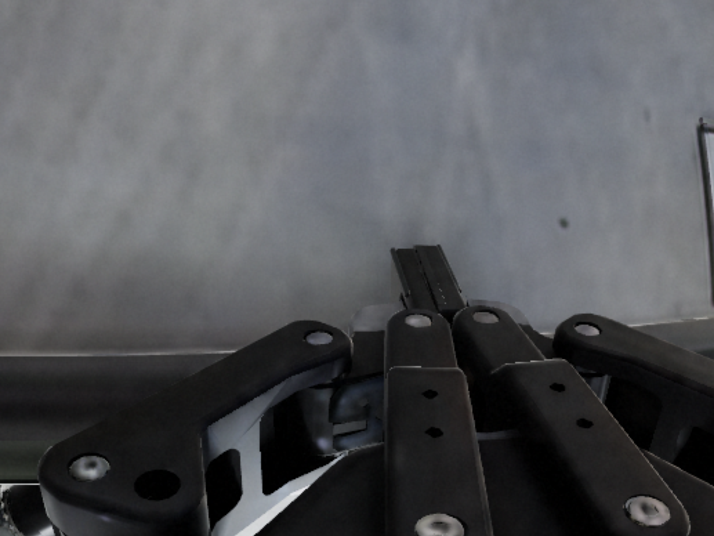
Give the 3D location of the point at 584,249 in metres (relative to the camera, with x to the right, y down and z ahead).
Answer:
(0.074, -0.006, 0.219)

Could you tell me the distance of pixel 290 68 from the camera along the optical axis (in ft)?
0.623

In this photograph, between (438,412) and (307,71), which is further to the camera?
(307,71)

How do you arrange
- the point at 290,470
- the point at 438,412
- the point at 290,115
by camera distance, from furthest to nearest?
the point at 290,115, the point at 290,470, the point at 438,412

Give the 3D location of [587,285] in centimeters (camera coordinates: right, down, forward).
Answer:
(7.4, 0.6, 21.8)

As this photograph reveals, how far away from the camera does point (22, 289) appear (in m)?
0.160

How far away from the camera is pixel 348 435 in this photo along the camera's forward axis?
0.121m

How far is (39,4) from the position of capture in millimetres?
166

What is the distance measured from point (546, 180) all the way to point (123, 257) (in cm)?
13.0

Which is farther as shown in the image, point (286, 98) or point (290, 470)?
point (286, 98)

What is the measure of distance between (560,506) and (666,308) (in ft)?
0.548

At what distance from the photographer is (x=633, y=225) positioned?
0.227 m

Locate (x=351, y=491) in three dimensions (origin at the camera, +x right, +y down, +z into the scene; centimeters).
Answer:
(-0.1, 2.9, 8.7)

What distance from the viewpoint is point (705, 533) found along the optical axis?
0.257 feet

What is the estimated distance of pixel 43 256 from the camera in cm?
16.2

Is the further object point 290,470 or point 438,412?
point 290,470

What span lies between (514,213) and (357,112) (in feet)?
0.188

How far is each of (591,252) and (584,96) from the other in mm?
53

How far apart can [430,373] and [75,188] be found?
0.361ft

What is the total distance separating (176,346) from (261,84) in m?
0.074

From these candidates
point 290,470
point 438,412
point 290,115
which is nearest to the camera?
point 438,412

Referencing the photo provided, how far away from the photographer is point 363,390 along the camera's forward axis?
118 millimetres

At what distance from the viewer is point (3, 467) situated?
15.5cm
